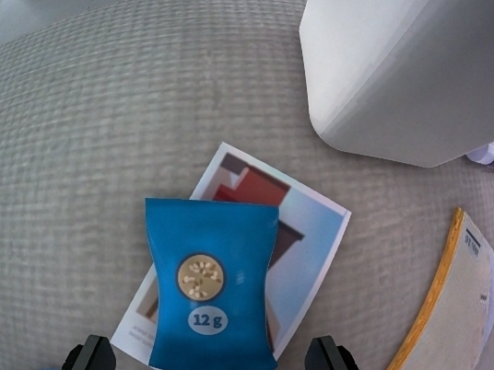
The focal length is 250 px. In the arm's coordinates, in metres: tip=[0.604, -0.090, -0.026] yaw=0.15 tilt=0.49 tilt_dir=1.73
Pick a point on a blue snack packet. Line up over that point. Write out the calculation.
Blue snack packet: at (203, 316)
Spot straight below the gripper: (210, 336)
Error right in the picture ≈ -0.003 m
Error up in the picture ≈ 0.012 m
Picture right, in the arm's axes = (cos(yaw), sin(yaw)) = (cos(0.15), sin(0.15)) = (0.989, 0.149)
Picture up, in the arm's axes = (-sin(yaw), cos(yaw)) = (-0.149, 0.989)
Move = error right · picture right + error up · picture up = -0.003 · (0.989, 0.149) + 0.012 · (-0.149, 0.989) = (-0.005, 0.011) m
New position = tip + move = (0.604, -0.090) + (-0.005, 0.011) = (0.599, -0.079) m
Distance to move = √((-0.005)² + 0.011²) = 0.012 m
Lined up before moving (within 0.02 m)? 0.012 < 0.02, so yes
